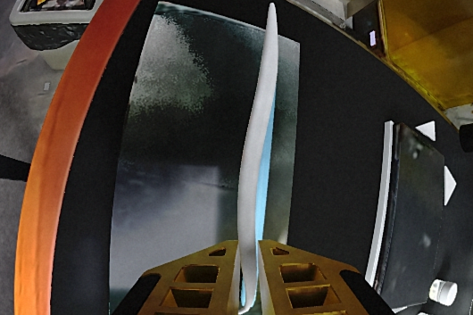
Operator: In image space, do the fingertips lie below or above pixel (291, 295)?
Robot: above
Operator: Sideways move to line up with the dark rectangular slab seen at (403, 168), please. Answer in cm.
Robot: 12.0 to the right
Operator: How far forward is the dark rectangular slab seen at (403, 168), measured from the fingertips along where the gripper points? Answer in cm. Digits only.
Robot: 8.5
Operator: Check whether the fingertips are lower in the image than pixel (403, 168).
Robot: yes
